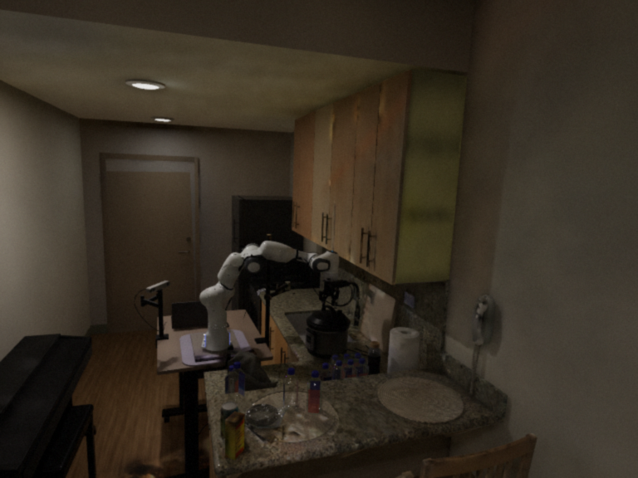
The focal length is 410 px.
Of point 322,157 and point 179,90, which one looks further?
point 322,157

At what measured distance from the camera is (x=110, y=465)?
2.72 metres

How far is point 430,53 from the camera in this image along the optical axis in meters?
1.87

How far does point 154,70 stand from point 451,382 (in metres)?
2.20

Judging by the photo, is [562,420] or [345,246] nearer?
[562,420]

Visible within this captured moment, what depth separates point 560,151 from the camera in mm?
1471

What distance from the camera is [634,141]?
4.031 feet

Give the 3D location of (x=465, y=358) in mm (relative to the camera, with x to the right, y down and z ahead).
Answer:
(714, 585, 1987)

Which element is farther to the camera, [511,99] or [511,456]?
[511,99]

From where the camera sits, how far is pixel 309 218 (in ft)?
10.87

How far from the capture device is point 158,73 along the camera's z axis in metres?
2.20

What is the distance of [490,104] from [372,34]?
0.60 m

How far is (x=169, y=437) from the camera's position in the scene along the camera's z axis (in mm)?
3019

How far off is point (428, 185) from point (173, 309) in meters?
1.89

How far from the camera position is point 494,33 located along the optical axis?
5.811ft

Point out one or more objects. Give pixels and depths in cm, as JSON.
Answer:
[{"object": "black domed lid", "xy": [317, 324], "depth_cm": 245.5}, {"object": "round woven placemat", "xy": [423, 406], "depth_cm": 179.5}, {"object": "cabinet door", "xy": [343, 201], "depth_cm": 259.7}, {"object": "bar stool", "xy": [466, 462], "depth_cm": 133.6}, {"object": "clear water bottle", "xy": [292, 392], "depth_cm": 169.7}]

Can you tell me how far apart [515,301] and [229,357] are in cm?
155.9

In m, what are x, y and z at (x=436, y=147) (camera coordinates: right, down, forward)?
(0.564, -0.440, 1.958)
